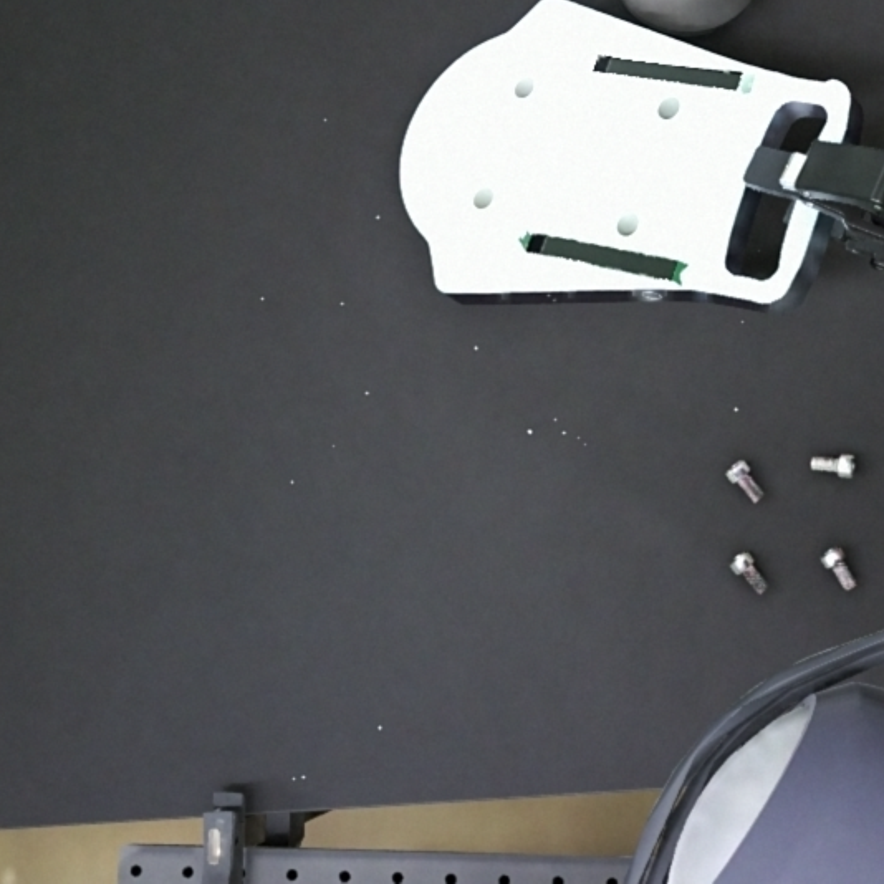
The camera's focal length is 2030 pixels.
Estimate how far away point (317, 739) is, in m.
1.155
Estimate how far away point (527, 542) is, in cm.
116.9
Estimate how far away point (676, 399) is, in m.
1.180
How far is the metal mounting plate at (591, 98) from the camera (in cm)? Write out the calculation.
Physical span: about 15.9 cm
Edges: (583, 302), (664, 36)
Apparent span = sqrt((664 - 583)^2 + (302 - 36)^2) = 278 px
Depth = focal length * physical span / apparent span = 2030 * 15.9 / 278 = 116.1 cm
